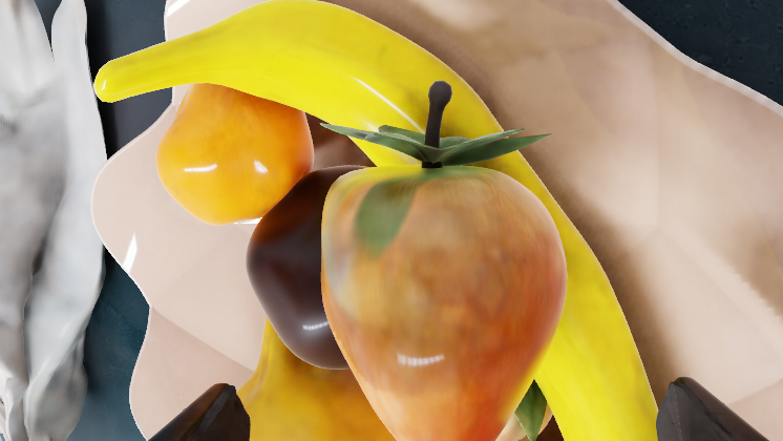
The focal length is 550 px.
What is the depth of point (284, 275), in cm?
14.0
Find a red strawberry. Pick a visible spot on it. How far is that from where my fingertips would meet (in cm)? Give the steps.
Where the fingertips would meet: pixel (454, 419), depth ~ 9.5 cm
Red strawberry: pixel (484, 310), depth ~ 9.1 cm
Forward = object depth - fingertip depth = 9.1 - 9.5 = -0.4 cm
Right of the fingertips ~ 0.5 cm
Down from the fingertips ~ -2.3 cm
Straight-line distance = sqrt(forward**2 + right**2 + down**2) = sqrt((-0.4)**2 + 0.5**2 + (-2.3)**2) = 2.4 cm
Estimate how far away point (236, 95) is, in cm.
14.0
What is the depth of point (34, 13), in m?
0.29
